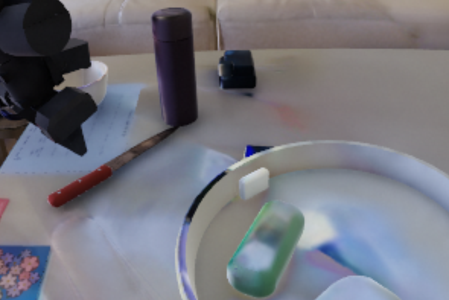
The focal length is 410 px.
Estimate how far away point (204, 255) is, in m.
0.38
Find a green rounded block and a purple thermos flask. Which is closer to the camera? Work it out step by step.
Green rounded block: at (270, 244), depth: about 32.9 cm
Purple thermos flask: at (178, 63), depth: about 62.7 cm
Compare the depths: 32.9 < 62.7
Closer to the camera: green rounded block
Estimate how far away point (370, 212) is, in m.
0.41
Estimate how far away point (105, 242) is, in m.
0.47
